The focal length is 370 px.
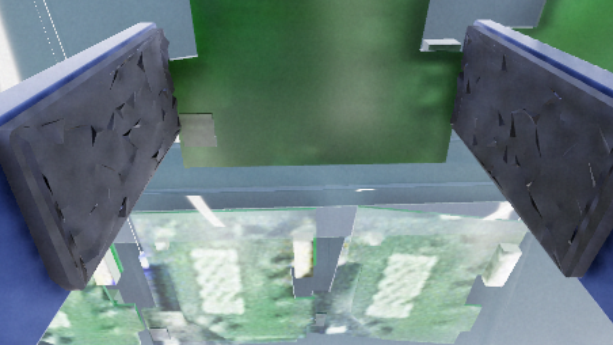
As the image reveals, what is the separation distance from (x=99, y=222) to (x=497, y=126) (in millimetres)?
71

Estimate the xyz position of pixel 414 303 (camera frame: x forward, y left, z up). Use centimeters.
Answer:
(17.4, -4.9, -5.9)

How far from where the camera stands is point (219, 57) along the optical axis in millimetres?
82

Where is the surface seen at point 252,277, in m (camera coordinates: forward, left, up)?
(0.163, 0.023, -0.044)

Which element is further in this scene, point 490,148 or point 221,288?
point 221,288

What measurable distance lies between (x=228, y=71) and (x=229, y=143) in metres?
0.019

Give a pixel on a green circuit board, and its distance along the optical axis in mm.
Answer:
[335,82], 86 mm

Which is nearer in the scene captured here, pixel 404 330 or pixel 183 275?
pixel 183 275

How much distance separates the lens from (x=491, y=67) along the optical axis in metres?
0.071

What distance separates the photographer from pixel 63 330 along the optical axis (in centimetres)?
18.3

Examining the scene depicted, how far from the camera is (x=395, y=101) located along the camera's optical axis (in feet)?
0.291

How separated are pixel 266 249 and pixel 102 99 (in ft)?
0.349

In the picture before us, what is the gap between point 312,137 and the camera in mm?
94

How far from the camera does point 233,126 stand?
0.092 m

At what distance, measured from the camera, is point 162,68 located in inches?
3.13

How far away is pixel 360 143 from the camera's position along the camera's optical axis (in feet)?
0.313

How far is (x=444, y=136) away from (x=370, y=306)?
106 mm

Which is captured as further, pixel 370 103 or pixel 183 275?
pixel 183 275
